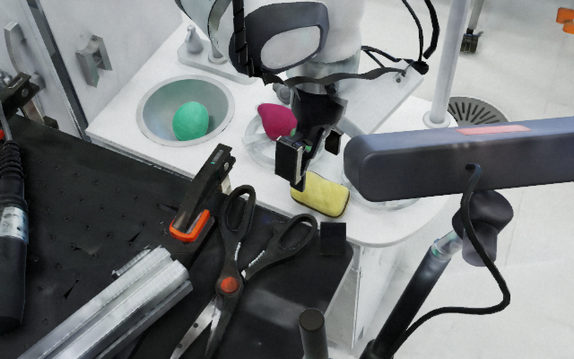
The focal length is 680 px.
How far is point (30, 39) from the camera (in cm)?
96.9
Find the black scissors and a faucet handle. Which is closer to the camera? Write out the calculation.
Black scissors: pixel (221, 312), depth ≈ 62.2 cm
Faucet handle: pixel (194, 41), depth ≈ 118.5 cm
Depths: 62.2 < 118.5
Closer: black scissors
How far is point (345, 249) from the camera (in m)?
0.66
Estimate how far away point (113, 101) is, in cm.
116.1
